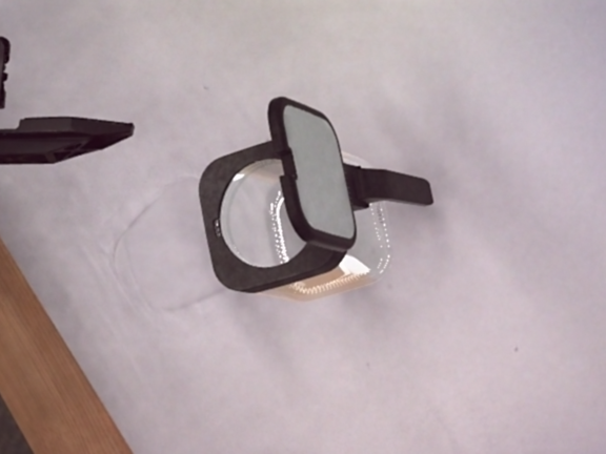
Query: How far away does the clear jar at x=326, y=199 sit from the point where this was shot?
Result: 963 mm
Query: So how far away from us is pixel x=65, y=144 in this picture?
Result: 937 mm
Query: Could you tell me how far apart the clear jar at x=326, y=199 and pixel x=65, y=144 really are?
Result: 131 mm
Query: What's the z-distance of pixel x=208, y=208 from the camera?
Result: 1040 mm
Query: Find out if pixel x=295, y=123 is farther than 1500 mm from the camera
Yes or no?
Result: No
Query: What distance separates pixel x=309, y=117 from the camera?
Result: 973 mm
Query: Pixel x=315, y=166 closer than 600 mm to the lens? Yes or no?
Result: No
